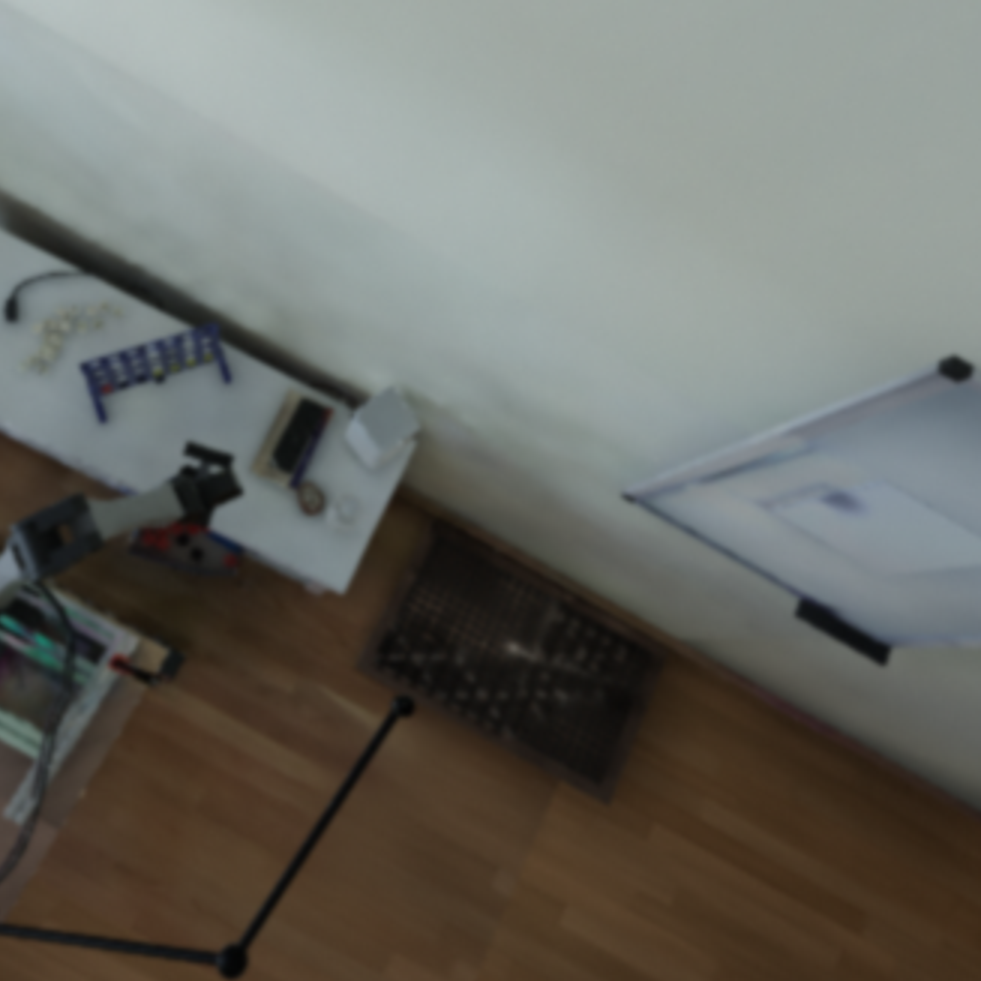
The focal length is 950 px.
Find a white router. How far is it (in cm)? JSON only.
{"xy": [379, 427], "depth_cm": 186.6}
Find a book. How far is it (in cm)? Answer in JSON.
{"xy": [280, 427], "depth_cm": 200.1}
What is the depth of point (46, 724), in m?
1.626
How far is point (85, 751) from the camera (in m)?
1.687
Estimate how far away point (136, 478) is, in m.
1.938
